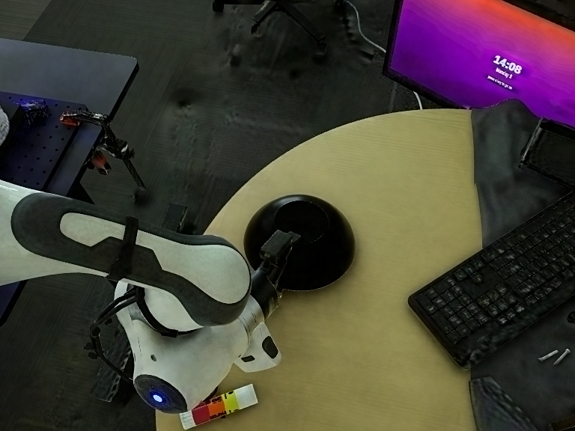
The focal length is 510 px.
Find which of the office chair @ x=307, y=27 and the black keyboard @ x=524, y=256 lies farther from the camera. The office chair.
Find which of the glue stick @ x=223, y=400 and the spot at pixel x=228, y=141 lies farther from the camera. The spot at pixel x=228, y=141.
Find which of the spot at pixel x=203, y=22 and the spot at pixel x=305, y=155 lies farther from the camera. The spot at pixel x=203, y=22.
